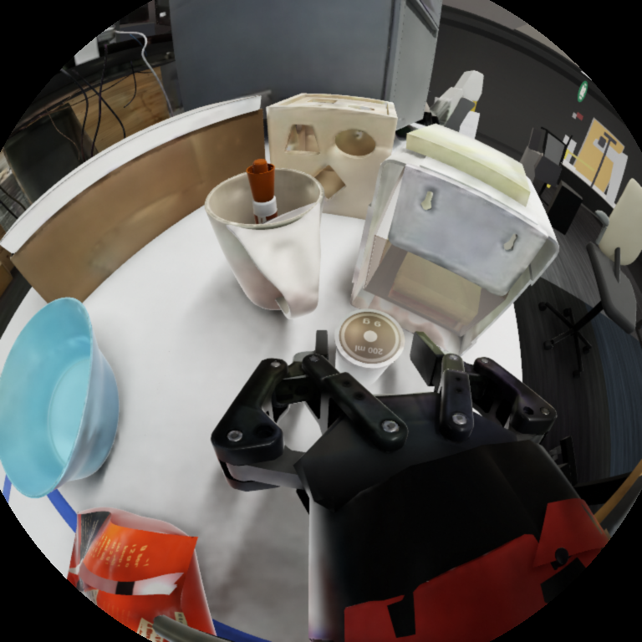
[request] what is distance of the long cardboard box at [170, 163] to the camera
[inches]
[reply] Roughly 9.2 in
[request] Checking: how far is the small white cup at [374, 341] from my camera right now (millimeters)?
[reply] Roughly 156 mm
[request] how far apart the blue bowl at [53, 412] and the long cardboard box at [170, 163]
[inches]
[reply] Roughly 12.9 in
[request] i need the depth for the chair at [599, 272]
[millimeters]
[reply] Roughly 675 mm
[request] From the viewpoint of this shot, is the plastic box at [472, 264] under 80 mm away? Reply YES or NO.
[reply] NO
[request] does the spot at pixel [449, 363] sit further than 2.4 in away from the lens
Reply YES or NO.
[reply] YES
